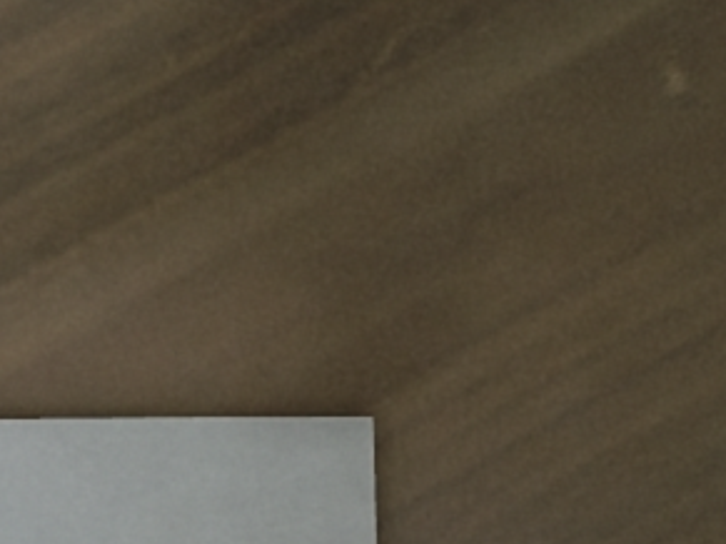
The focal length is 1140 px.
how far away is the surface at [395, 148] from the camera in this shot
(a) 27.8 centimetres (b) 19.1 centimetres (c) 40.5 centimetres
(b) 19.1 centimetres

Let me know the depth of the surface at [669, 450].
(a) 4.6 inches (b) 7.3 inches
(b) 7.3 inches

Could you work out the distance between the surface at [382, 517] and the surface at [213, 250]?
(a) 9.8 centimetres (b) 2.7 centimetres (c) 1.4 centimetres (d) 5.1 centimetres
(d) 5.1 centimetres

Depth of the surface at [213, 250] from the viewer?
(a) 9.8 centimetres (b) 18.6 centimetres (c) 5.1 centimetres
(b) 18.6 centimetres

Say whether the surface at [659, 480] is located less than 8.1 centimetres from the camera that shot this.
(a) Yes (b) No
(b) No

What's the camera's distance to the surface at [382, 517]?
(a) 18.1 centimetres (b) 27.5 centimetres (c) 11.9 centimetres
(a) 18.1 centimetres

